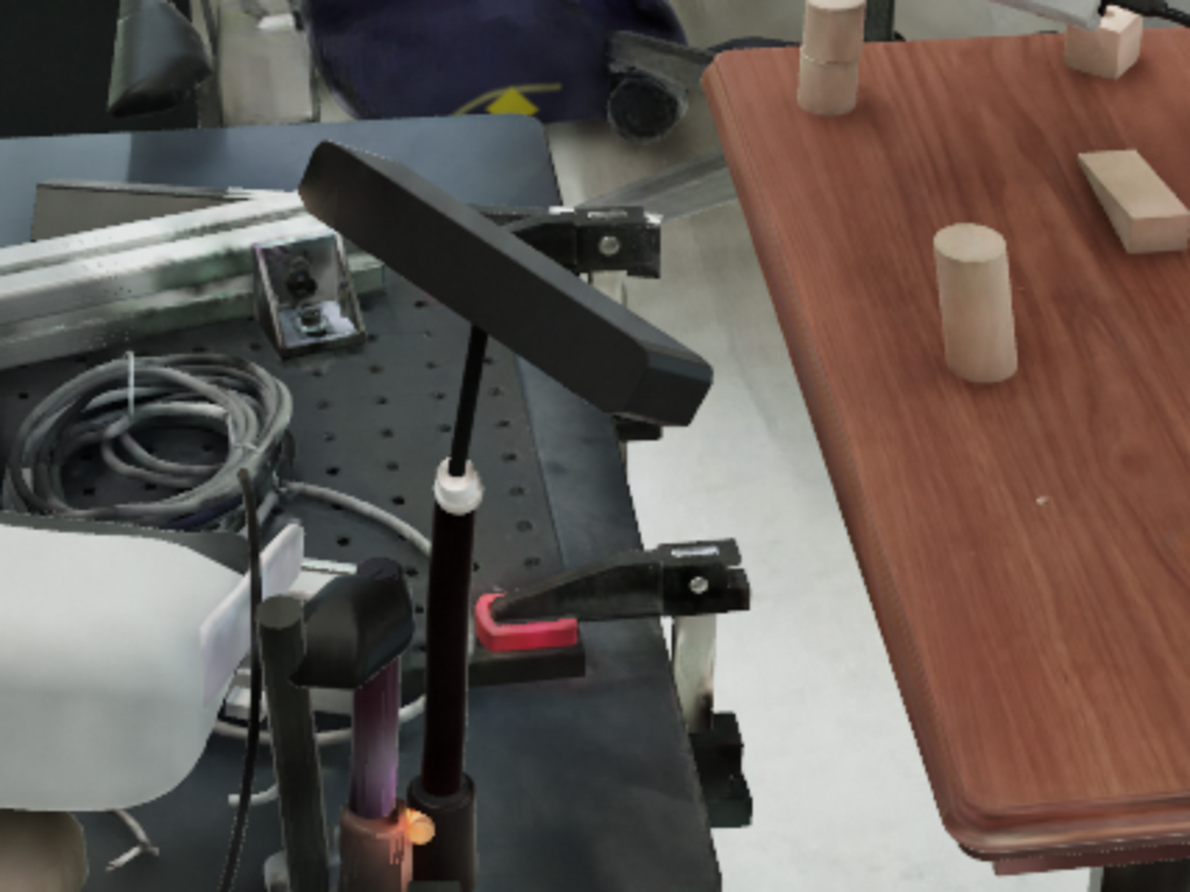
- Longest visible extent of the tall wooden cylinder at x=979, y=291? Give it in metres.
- 0.07 m
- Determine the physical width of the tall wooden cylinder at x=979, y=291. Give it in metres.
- 0.03 m
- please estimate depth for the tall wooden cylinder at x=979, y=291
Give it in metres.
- 1.50 m
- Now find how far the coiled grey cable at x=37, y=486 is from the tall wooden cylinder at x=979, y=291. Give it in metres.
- 0.40 m
